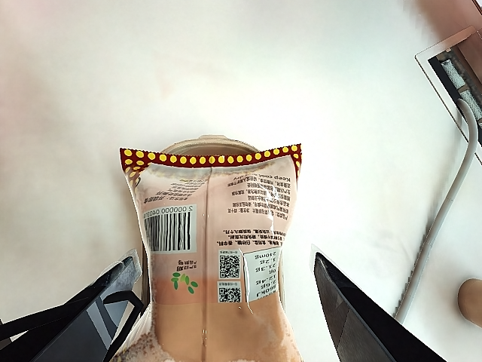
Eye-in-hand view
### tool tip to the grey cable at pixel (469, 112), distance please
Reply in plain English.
The grey cable is located 15 inches from the end effector's fingertips.

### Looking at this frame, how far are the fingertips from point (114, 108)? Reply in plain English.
Distance from the claw tips to point (114, 108) is estimated at 8 inches.

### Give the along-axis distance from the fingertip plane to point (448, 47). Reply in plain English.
The remaining forward travel before the fingers are even with point (448, 47) is 11 inches.

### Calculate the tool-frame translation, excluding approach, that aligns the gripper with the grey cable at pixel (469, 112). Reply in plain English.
The in-plane displacement from the gripper axis to the grey cable at pixel (469, 112) amounts to 12 inches to the right and 2 inches up.

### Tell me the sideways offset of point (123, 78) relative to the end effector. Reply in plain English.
I need to move sideways to line up with point (123, 78), and the move is 5 inches to the left.

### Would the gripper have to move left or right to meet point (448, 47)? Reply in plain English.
From the hand's current position, point (448, 47) is to the right.

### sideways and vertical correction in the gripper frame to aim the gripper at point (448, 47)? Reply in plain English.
The alignment correction needed for point (448, 47) in the gripper's frame is 12 inches to the right and 5 inches up.

